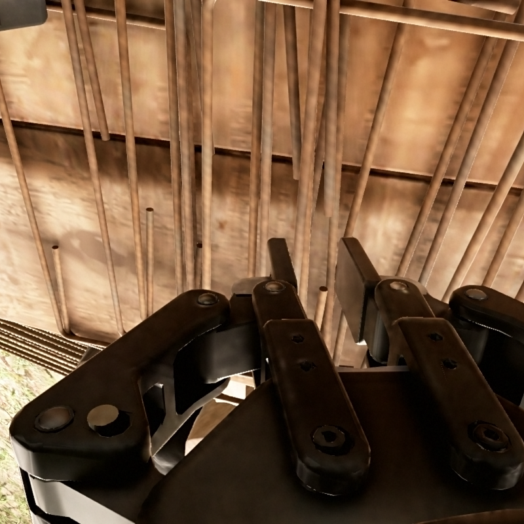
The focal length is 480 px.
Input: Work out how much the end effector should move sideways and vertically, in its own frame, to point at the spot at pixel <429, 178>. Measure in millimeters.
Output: 51 mm to the right, 23 mm up.
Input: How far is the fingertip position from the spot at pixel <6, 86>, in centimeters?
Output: About 17.5 cm.
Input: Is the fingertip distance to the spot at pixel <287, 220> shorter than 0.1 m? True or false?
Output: True.
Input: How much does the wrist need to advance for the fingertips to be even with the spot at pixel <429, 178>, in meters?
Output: About 0.029 m.
